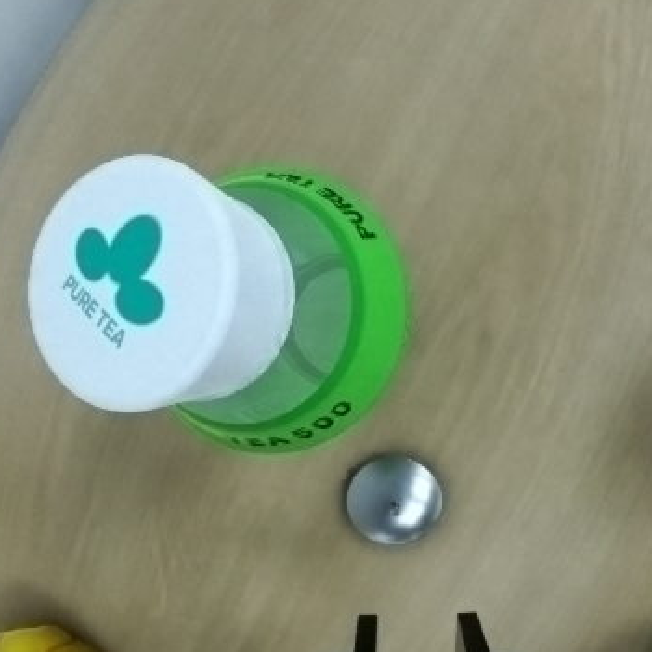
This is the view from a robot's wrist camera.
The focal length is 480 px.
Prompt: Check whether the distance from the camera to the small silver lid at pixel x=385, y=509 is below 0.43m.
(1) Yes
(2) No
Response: (1)

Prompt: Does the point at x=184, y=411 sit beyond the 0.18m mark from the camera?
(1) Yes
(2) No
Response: (2)

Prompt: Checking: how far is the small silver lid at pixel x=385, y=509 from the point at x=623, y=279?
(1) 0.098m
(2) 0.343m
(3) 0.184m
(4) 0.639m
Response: (3)

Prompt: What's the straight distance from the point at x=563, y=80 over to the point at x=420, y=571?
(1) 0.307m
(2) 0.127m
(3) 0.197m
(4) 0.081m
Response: (1)

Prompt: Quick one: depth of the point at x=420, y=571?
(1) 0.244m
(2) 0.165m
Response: (1)

